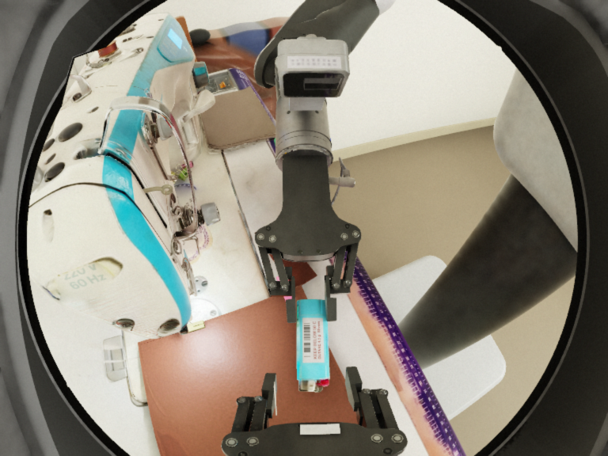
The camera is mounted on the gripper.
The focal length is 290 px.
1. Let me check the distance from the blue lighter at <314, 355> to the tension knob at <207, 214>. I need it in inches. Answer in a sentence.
The segment joining the blue lighter at <314, 355> and the tension knob at <207, 214> has a length of 5.4 in.
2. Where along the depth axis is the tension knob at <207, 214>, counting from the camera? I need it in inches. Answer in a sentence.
Measured from the camera, the tension knob at <207, 214> is 8.1 in away.
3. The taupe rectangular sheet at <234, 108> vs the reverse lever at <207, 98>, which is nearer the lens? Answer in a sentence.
Of the taupe rectangular sheet at <234, 108> and the reverse lever at <207, 98>, nearest the camera position is the reverse lever.
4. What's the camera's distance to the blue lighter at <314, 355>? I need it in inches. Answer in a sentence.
The range from the camera to the blue lighter at <314, 355> is 8.5 in.
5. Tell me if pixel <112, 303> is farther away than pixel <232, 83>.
No
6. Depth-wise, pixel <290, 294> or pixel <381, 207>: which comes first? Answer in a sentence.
Checking pixel <290, 294> against pixel <381, 207>, the one with less depth is pixel <290, 294>.
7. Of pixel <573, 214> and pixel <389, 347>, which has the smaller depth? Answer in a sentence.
Between pixel <573, 214> and pixel <389, 347>, the one that comes first in depth is pixel <573, 214>.
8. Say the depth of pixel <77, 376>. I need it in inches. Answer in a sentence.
From the viewpoint of this photo, pixel <77, 376> is 9.3 in away.
